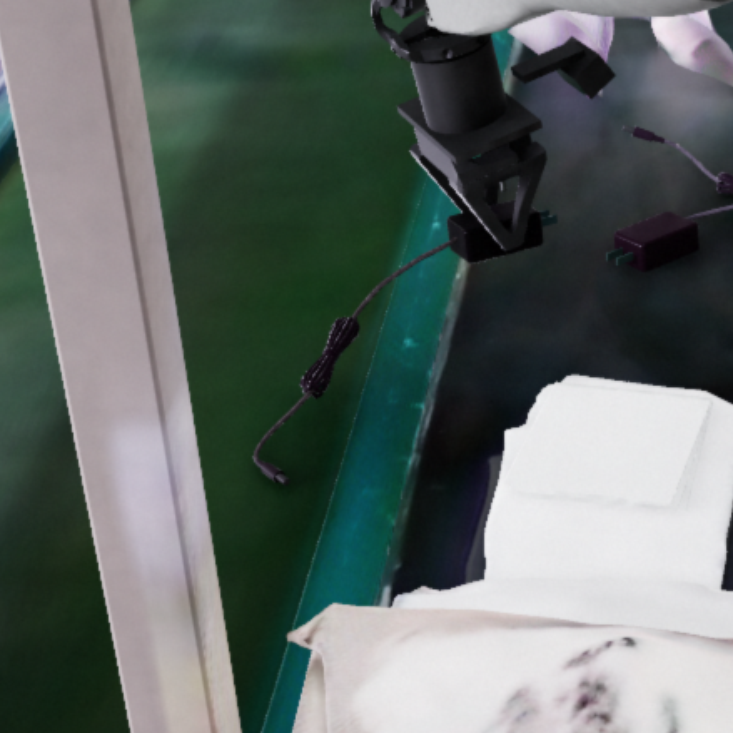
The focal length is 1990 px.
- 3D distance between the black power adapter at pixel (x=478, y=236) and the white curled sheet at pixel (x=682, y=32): 0.55 meters
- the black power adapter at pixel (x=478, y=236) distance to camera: 1.39 meters
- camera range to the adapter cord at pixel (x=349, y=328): 1.41 meters
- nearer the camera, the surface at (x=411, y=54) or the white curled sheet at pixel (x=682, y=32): the surface at (x=411, y=54)
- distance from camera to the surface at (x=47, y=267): 0.75 meters
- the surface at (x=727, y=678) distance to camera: 0.94 meters
